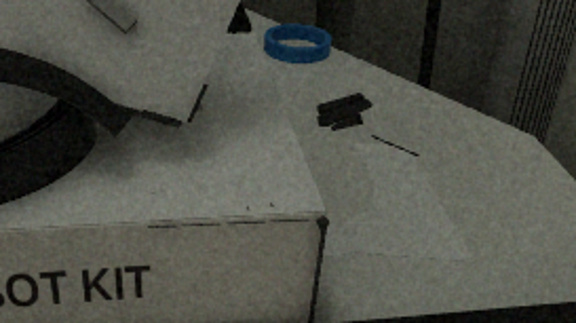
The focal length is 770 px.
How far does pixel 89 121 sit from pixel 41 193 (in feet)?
0.232

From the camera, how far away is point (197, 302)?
541 millimetres

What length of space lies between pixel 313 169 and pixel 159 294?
11.15 inches

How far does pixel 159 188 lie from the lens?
1.742ft

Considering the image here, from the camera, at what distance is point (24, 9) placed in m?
0.537

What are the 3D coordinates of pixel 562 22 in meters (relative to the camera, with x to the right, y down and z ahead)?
(0.396, -0.200, 1.140)

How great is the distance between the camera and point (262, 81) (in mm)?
690

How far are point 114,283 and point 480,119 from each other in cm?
52.2

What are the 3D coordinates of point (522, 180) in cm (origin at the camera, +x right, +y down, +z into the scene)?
(23.6, 2.0, 78.4)

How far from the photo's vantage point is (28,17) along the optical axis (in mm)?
537

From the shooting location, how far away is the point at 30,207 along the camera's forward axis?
0.502 metres

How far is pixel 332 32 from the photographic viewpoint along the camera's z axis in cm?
198.7

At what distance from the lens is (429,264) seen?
25.75 inches

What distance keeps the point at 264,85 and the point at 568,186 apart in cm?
32.9

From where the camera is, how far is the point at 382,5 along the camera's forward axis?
1.878 metres

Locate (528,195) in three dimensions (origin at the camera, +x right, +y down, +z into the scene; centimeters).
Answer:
(23.5, 3.4, 76.0)
